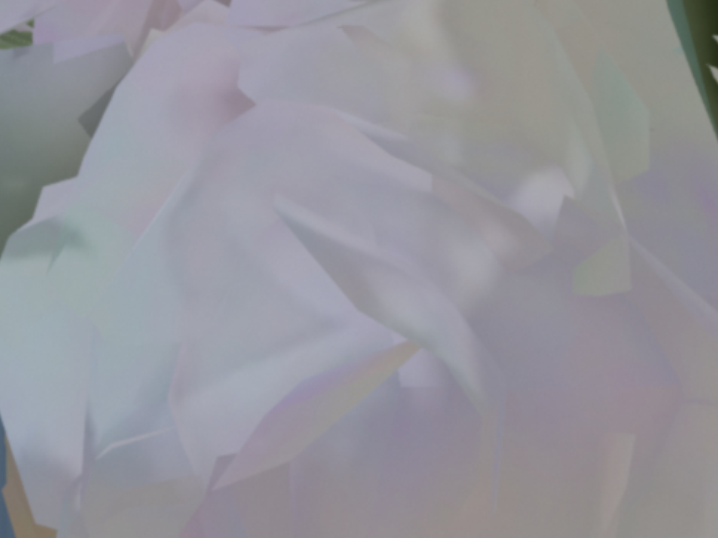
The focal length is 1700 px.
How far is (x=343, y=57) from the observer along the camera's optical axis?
0.11 m

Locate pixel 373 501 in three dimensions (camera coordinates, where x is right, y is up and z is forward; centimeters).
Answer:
(0.1, -1.5, 11.0)

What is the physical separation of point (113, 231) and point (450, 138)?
0.03m

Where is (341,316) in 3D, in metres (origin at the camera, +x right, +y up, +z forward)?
(-0.001, -0.003, 0.110)

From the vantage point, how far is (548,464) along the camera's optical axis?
0.11 meters

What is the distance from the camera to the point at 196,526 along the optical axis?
10.5cm

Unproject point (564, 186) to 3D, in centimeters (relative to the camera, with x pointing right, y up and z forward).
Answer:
(1.3, 0.5, 11.1)

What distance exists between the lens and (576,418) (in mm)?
108

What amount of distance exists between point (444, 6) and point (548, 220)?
0.051 feet

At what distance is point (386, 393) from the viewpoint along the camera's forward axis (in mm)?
108

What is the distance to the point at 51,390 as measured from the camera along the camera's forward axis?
125 mm

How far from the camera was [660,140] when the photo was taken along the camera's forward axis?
0.381 ft

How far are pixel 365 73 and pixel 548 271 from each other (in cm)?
1.8

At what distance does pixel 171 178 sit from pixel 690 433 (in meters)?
0.04

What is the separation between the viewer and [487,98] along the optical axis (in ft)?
0.37

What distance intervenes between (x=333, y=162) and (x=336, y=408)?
0.79 inches

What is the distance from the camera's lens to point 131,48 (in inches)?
6.07
